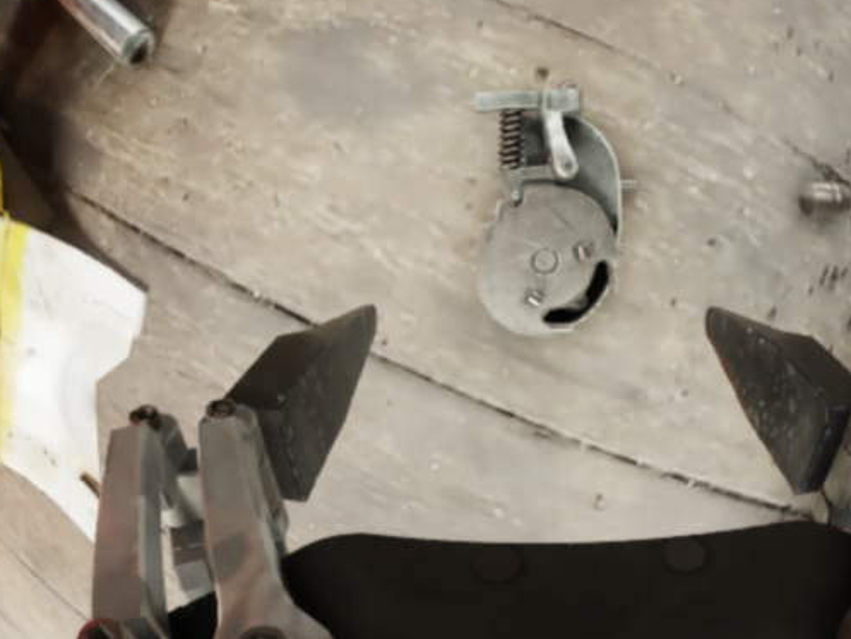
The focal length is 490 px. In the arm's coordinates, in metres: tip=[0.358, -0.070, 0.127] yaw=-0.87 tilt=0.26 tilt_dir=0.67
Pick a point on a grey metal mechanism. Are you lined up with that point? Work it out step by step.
Grey metal mechanism: at (535, 274)
Spot straight below the gripper: (532, 285)
Gap right in the image: about 0.000 m
Gap up in the image: about 0.004 m
Image right, in the arm's axes = (cos(yaw), sin(yaw)) = (cos(-0.87), sin(-0.87)) = (0.645, -0.764)
Image up, in the arm's axes = (-sin(yaw), cos(yaw)) = (0.764, 0.645)
Move = gap right * image right + gap up * image up = 0.000 * (0.645, -0.764) + 0.004 * (0.764, 0.645) = (0.003, 0.003) m
Goal = tip + move = (0.358, -0.070) + (0.003, 0.003) = (0.361, -0.067) m
Distance to move = sqrt(0.003^2 + 0.003^2) = 0.004 m
Lined up (within 0.02 m)? 0.004 < 0.02, so yes
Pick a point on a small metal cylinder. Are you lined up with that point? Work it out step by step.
Small metal cylinder: at (826, 197)
Spot straight below the gripper: (532, 285)
Gap right in the image: about 0.146 m
Gap up in the image: about 0.040 m
Image right, in the arm's axes = (cos(yaw), sin(yaw)) = (cos(-0.87), sin(-0.87)) = (0.645, -0.764)
Image up, in the arm's axes = (-sin(yaw), cos(yaw)) = (0.764, 0.645)
Move = gap right * image right + gap up * image up = 0.146 * (0.645, -0.764) + 0.040 * (0.764, 0.645) = (0.125, -0.086) m
Goal = tip + move = (0.358, -0.070) + (0.125, -0.086) = (0.483, -0.156) m
Distance to move = sqrt(0.125^2 + (-0.086)^2) = 0.152 m
Lined up (within 0.02 m)? 0.152 >= 0.02, so no
